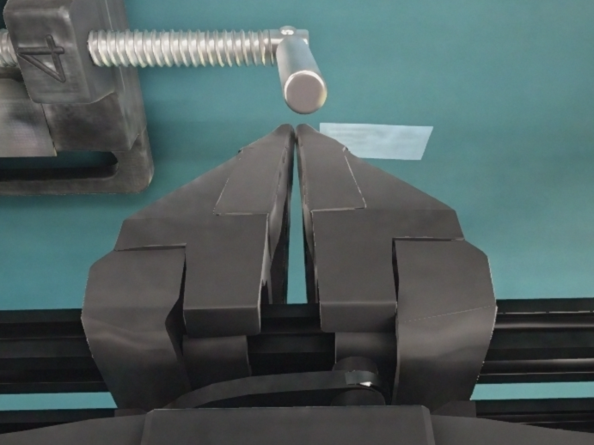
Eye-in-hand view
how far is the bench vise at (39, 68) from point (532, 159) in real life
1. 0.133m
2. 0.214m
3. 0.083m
2.
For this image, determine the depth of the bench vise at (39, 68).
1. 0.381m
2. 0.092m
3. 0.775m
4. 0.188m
4.
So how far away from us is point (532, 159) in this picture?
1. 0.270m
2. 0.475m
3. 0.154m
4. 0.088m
1.
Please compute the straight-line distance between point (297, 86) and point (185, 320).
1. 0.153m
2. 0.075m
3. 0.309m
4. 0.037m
2.
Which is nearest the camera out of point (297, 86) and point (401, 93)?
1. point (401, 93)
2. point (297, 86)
2.
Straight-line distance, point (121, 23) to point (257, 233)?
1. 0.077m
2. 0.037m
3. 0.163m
3.
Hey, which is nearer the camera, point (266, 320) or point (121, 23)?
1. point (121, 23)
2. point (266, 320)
2.
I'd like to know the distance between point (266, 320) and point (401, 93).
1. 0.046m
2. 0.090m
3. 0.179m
3.
